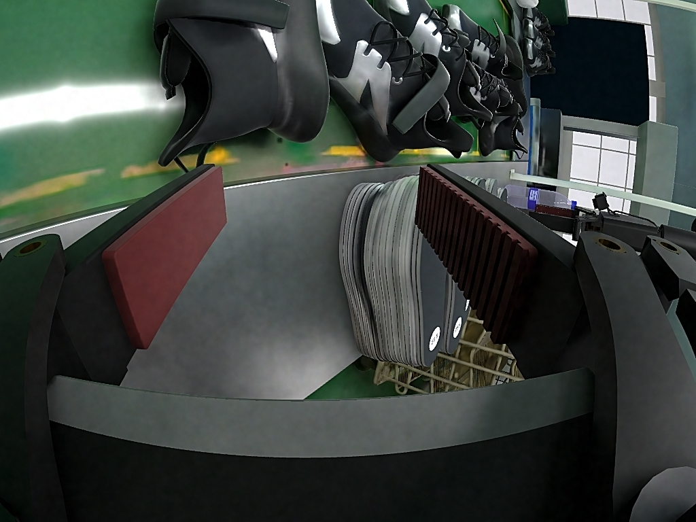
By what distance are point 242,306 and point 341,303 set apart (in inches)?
5.30

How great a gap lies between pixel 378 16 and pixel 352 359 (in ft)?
1.281

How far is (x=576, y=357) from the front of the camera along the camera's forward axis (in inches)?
1.75

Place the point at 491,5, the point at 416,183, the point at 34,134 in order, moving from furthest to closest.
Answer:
the point at 491,5 → the point at 416,183 → the point at 34,134

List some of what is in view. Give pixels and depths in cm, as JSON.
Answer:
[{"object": "dark grey insole", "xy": [455, 334], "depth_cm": 43.0}, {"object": "black sneaker", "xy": [217, 47], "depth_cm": 15.9}]

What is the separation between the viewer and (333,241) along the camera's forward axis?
0.338 meters

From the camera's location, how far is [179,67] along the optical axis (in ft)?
0.528

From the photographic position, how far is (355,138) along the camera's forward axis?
0.368m

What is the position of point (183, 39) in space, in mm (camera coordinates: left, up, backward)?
(93, 126, -147)

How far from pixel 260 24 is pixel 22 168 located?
16.7cm

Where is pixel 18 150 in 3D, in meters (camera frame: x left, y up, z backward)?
(0.193, 0.064, -0.122)

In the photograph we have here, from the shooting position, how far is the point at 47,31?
11.1 cm

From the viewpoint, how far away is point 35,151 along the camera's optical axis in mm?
132

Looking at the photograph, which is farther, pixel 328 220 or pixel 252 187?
pixel 328 220

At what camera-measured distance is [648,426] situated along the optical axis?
0.014m

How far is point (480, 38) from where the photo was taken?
0.479m

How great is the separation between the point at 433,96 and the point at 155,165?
235 millimetres
